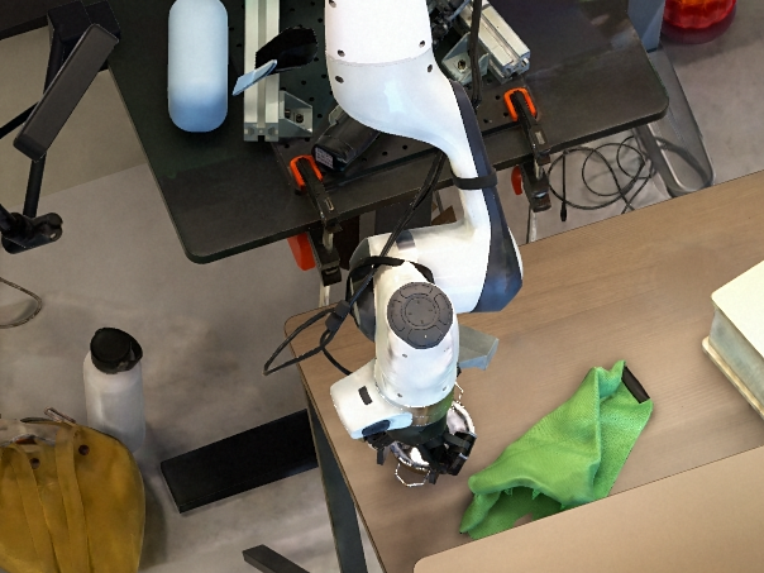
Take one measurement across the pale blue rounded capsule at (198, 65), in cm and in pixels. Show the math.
True size ~ 6.7 cm
Edge pixels: (168, 65), (227, 65)
Apparent size = 227 - 168 = 59 px
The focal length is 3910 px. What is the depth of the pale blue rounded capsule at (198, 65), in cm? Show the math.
Depth = focal length * true size / apparent size = 3910 * 6.7 / 59 = 444.0 cm
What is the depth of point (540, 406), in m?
4.464
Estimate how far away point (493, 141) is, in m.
4.567
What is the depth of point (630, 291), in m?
4.549
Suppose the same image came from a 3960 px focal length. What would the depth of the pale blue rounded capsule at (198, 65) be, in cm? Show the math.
Depth = focal length * true size / apparent size = 3960 * 6.7 / 59 = 449.7 cm
